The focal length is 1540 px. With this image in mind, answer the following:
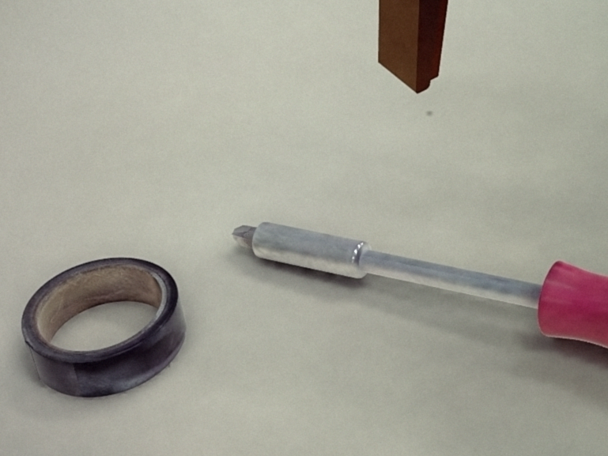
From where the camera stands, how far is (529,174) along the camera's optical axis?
0.449 m

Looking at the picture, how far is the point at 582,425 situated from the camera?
0.363 metres

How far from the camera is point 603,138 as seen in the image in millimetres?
458

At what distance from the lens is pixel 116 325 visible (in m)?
0.419

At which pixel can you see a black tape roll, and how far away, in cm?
(155, 356), 39.6 cm

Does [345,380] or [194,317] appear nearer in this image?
[345,380]

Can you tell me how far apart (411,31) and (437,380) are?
0.095 meters

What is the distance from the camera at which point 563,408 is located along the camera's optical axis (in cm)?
36.8

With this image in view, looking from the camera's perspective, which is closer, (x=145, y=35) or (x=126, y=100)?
(x=126, y=100)

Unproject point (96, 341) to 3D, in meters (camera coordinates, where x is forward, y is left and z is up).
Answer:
(0.415, 0.056, -0.030)

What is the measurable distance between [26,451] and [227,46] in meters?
0.199

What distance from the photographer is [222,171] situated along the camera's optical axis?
47.3 centimetres

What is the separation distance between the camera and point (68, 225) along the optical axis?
18.16 inches

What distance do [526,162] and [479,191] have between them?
1.9 centimetres

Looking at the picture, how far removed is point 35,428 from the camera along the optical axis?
0.390 meters

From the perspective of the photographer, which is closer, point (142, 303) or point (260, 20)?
point (142, 303)

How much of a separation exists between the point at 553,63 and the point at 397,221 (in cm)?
9.4

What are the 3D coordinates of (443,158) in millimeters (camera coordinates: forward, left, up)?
(462, -42, 21)
